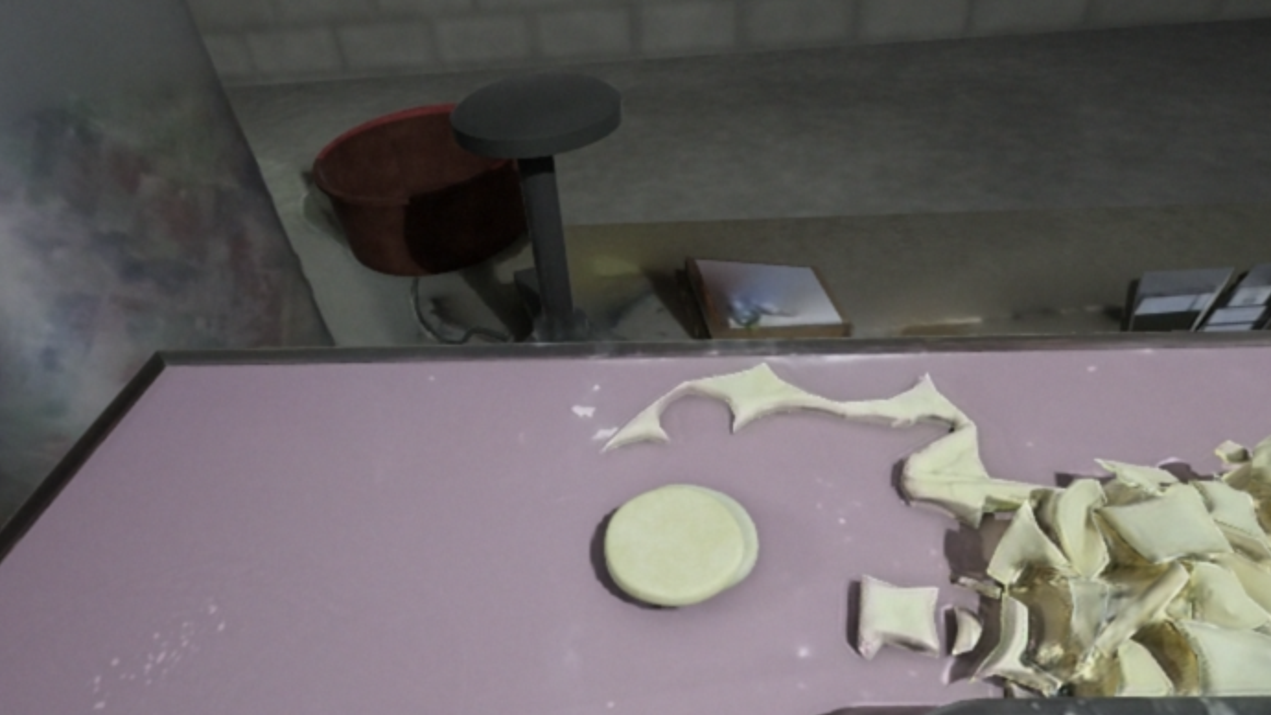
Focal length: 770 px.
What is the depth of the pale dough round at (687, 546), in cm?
40.4
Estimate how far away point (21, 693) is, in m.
0.398
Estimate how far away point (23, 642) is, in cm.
42.2
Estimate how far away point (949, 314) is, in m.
1.681
